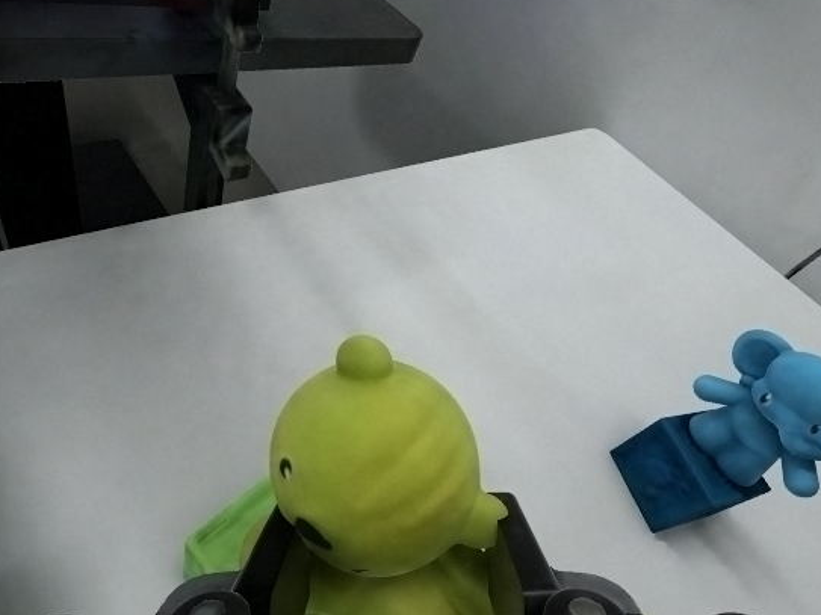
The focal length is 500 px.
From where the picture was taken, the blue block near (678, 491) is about 12.0in away.
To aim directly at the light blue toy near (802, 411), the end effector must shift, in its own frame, down.
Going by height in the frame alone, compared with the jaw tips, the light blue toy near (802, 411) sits higher.
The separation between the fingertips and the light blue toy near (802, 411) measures 9.6in.
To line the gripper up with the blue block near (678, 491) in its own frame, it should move 6.6in right and 3.2in down.
